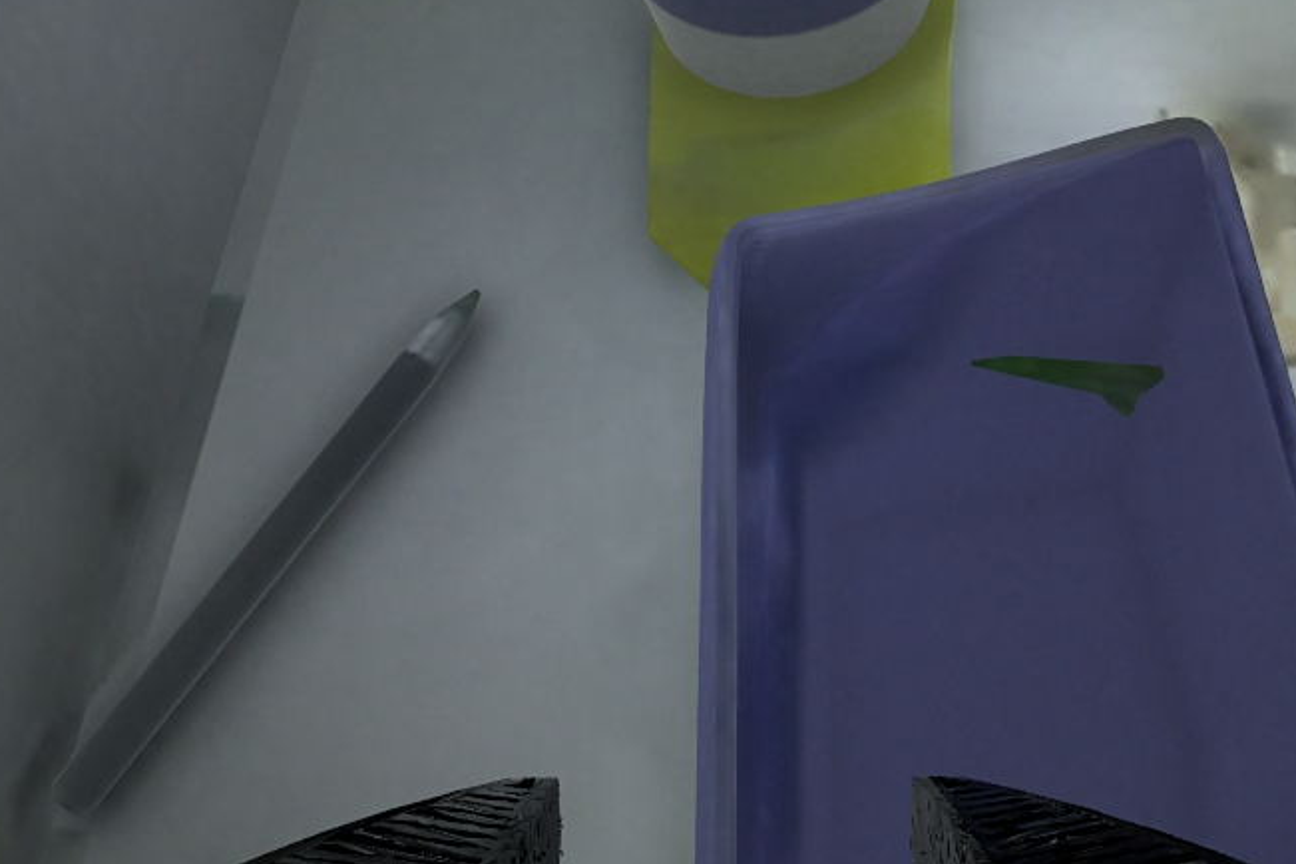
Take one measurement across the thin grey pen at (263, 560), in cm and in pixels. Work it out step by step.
True span ~ 12.8 cm
Endpoints: (63, 808), (480, 292)
Span in pixels = sqrt((480 - 63)**2 + (808 - 292)**2) = 663 px
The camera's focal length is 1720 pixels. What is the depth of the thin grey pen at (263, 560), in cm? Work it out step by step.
Depth = focal length * true span / span in pixels = 1720 * 12.8 / 663 = 33.2 cm
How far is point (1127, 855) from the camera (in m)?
0.159
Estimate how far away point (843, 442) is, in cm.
30.5
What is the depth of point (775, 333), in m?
0.291
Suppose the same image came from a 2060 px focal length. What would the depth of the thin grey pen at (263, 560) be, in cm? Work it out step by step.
Depth = focal length * true span / span in pixels = 2060 * 12.8 / 663 = 39.8 cm
